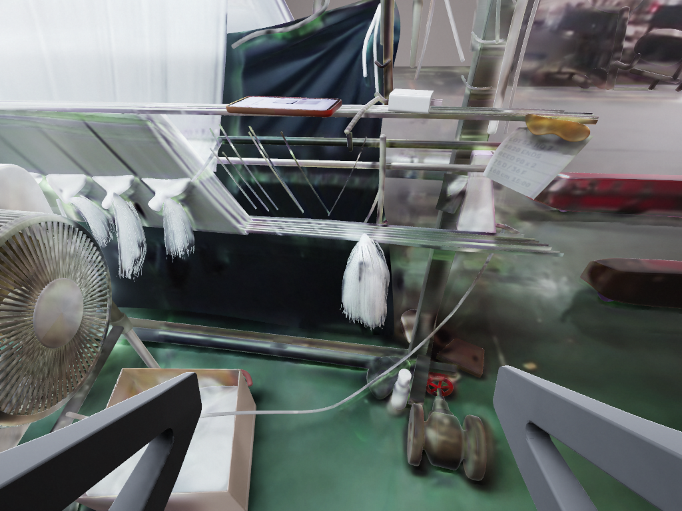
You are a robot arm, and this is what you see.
[request] Is the smartphone at 292,109 nearer to the point the photo was taken from than the metal valve at 430,433?
[reply] Yes.
[request] Is the white charger plug at 423,104 nearer to the point the photo was taken from than the small white bottle at 401,399?
[reply] Yes.
[request] Is the white cable at 274,411 nearer to the point the photo was taken from than the reddish-brown plate at 471,360?
[reply] Yes.
[request] Is the surface at 188,364 nearer to the point the photo was taken from than the surface at 502,284?
[reply] Yes.
[request] Is the surface at 544,409 nearer to the point the photo was taken from than the surface at 405,290?
[reply] Yes.
